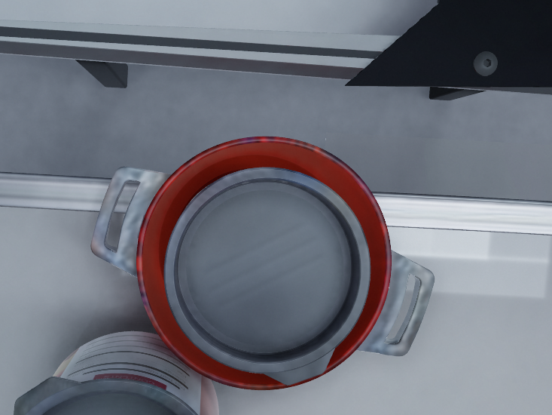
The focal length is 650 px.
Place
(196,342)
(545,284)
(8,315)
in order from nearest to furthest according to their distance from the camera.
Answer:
(196,342) → (8,315) → (545,284)

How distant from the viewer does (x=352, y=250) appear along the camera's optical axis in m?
0.222

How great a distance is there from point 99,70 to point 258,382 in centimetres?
66.7

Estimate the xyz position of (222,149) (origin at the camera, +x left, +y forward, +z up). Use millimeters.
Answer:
(18, 220, 19)

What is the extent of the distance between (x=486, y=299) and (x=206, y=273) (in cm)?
13.0

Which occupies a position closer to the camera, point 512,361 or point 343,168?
point 343,168

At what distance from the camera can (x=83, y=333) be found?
264 millimetres

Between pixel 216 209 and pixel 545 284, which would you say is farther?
pixel 545 284

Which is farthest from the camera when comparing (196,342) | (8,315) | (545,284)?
(545,284)

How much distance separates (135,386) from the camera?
183 mm

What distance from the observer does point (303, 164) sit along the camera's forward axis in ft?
0.834

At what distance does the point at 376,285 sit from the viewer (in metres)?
0.235

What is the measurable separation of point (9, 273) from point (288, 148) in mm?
126

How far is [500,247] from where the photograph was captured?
283mm

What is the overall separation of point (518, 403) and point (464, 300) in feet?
0.167

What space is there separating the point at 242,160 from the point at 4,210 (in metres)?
0.099

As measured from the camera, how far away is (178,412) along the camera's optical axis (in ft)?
0.606

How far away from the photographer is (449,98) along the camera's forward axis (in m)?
1.026

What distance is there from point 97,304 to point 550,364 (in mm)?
193

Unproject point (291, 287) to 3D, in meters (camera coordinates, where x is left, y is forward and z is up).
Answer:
(-0.005, 0.221, -0.027)

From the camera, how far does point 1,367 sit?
0.854 ft

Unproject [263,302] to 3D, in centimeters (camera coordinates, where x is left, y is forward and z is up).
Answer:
(0.4, 22.0, -3.2)

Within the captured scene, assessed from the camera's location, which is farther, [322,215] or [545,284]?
[545,284]
